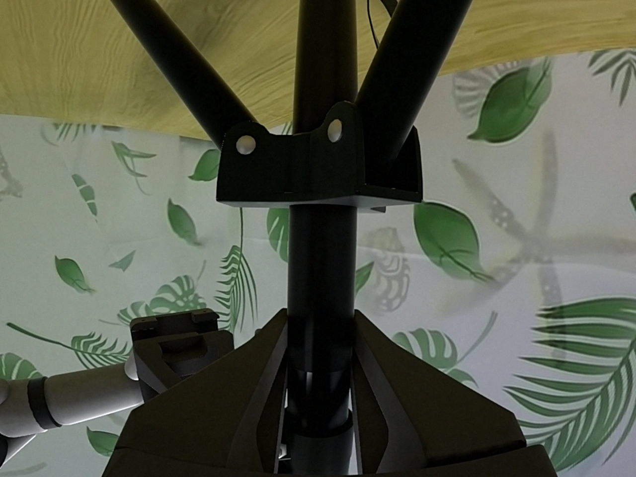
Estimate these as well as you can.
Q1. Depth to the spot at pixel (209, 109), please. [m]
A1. approx. 0.097 meters

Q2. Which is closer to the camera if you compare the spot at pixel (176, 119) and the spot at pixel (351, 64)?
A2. the spot at pixel (351, 64)

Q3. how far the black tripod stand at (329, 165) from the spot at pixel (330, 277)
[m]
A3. approx. 0.033 meters

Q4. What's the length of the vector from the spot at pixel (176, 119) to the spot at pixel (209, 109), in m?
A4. approx. 0.476 meters

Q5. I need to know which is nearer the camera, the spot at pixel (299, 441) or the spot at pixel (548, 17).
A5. the spot at pixel (299, 441)

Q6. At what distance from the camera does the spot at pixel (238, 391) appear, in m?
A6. approx. 0.054 meters

